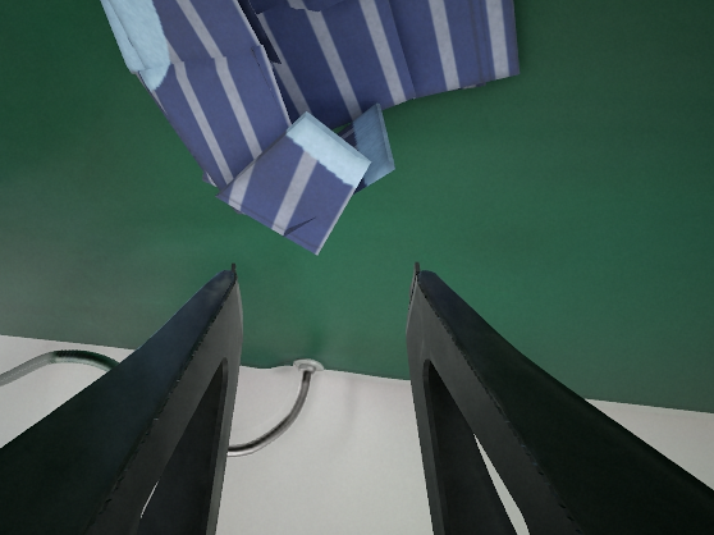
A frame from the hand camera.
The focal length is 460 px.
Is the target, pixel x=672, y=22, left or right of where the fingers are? From what I can see, right.
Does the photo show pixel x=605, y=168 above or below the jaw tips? In the photo, pixel x=605, y=168 is above the jaw tips.
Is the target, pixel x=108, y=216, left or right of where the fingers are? From what I can see, left.
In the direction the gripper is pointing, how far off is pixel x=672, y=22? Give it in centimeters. 16.4 cm from the fingertips.
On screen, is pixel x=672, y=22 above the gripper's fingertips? Yes.
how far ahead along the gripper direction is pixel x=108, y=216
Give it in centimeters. Looks like 28.3 cm.
